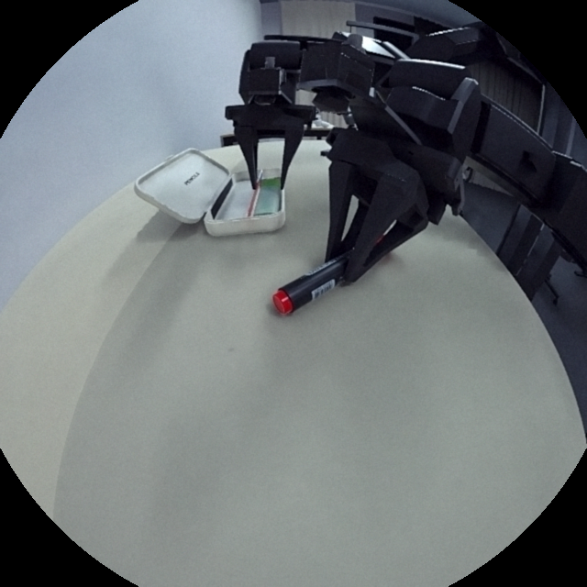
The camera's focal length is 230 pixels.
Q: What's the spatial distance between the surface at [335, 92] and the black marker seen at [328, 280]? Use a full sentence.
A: The Euclidean distance from the surface at [335, 92] to the black marker seen at [328, 280] measures 0.114 meters.
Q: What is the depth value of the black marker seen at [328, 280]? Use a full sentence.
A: The distance from the camera to the black marker seen at [328, 280] comes out to 0.153 meters.
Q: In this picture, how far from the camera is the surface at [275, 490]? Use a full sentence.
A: The distance from the camera to the surface at [275, 490] is 0.078 meters.
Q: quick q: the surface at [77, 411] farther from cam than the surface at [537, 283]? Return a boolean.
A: false
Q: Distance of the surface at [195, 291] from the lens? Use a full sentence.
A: The surface at [195, 291] appears at a camera distance of 0.172 meters.
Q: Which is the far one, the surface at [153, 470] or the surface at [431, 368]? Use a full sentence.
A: Between the surface at [153, 470] and the surface at [431, 368], the one lying at greater depth is the surface at [431, 368].
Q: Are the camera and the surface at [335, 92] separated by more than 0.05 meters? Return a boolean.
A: true
